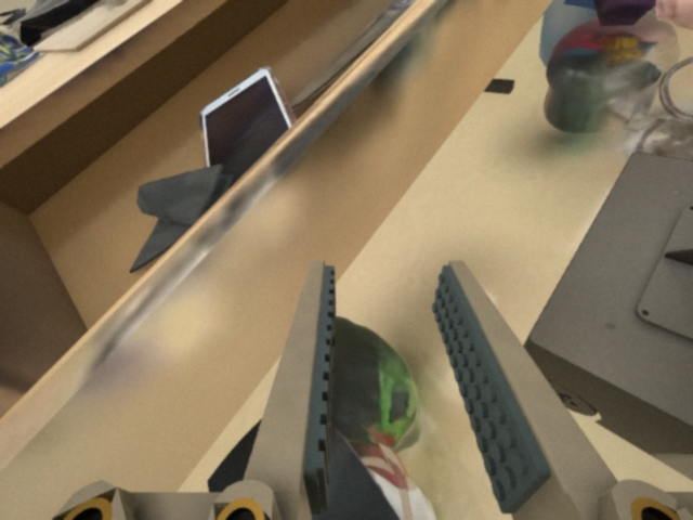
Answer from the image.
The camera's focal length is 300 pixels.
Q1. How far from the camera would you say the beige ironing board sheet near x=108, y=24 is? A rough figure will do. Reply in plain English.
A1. From the lens, the beige ironing board sheet near x=108, y=24 is about 30 centimeters away.

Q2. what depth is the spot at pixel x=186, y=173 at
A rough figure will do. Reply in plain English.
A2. The spot at pixel x=186, y=173 sits 21 centimeters from the camera.

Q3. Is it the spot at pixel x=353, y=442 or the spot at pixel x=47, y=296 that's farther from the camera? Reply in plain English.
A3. From the camera's viewpoint, the farther of the spot at pixel x=353, y=442 and the spot at pixel x=47, y=296 is the spot at pixel x=353, y=442.

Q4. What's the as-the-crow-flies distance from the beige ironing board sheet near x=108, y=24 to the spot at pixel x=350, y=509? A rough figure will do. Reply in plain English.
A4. Going straight from the beige ironing board sheet near x=108, y=24 to the spot at pixel x=350, y=509 covers 67 centimeters.

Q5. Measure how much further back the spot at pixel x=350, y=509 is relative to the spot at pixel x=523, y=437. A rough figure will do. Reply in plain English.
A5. Relative to the spot at pixel x=523, y=437, the spot at pixel x=350, y=509 is further back by 39 centimeters.

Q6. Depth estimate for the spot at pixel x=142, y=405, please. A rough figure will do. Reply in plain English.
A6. The spot at pixel x=142, y=405 sits 10 centimeters from the camera.

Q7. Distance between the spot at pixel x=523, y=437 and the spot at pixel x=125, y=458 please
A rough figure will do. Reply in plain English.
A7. The direct distance between the spot at pixel x=523, y=437 and the spot at pixel x=125, y=458 works out to 13 centimeters.

